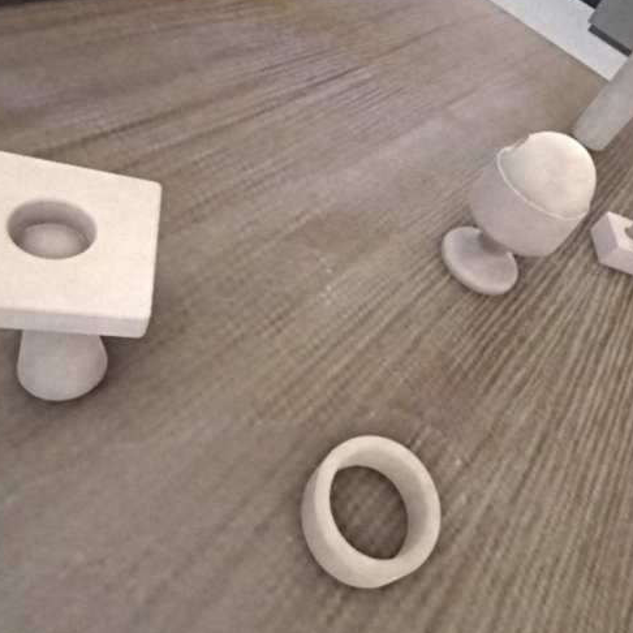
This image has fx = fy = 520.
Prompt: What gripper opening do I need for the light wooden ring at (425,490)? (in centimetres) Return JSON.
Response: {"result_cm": 4.3}

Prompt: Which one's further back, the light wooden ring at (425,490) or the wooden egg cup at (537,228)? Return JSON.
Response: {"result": "wooden egg cup"}

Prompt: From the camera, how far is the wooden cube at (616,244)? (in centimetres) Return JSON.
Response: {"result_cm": 30.0}

